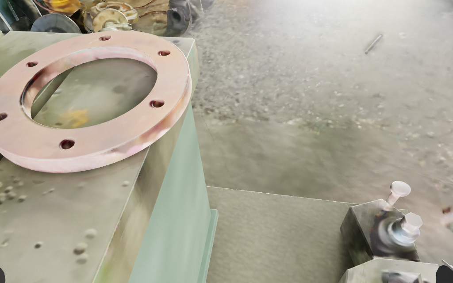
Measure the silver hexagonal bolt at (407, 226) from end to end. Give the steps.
True size: about 7.7 cm
Edge pixels: (398, 240), (416, 214)
Size in pixels = sqrt((416 - 398)^2 + (240 - 214)^2) = 32 px
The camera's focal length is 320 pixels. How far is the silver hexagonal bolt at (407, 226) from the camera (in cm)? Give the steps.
Depth = focal length * true size / size in pixels = 320 * 7.7 / 32 = 77.0 cm
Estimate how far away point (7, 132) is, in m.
0.367
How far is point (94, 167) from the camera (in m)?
0.350
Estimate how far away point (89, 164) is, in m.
0.345
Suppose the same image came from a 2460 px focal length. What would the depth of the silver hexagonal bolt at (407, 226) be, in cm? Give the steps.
Depth = focal length * true size / size in pixels = 2460 * 7.7 / 32 = 591.9 cm
